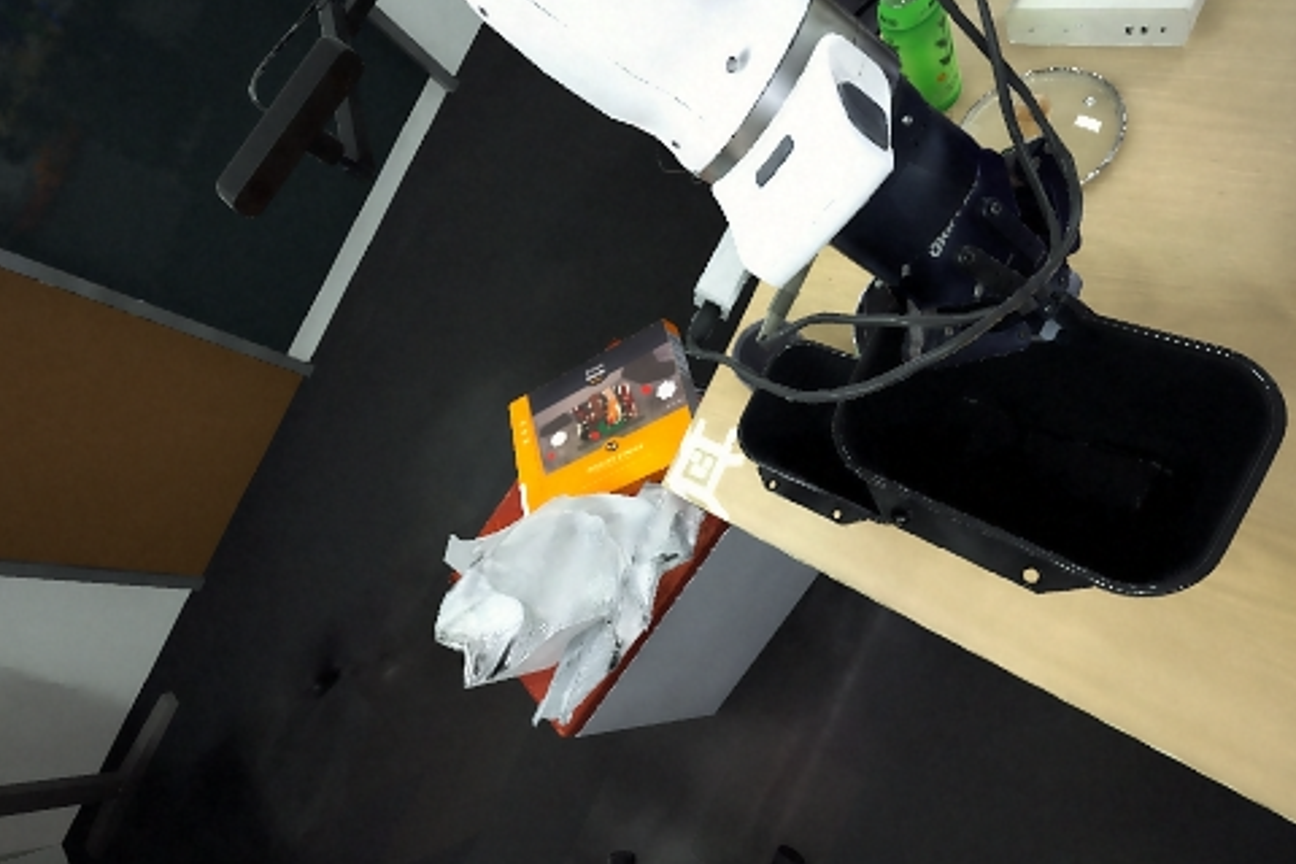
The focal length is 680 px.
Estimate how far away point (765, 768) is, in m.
1.439
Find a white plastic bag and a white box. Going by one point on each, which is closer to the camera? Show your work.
White plastic bag: at (573, 546), depth ≈ 89.9 cm
White box: at (1073, 1), depth ≈ 72.2 cm
Depths: 72.2 < 89.9
Closer to the camera: white box
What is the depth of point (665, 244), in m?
1.995
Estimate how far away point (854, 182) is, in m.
0.230
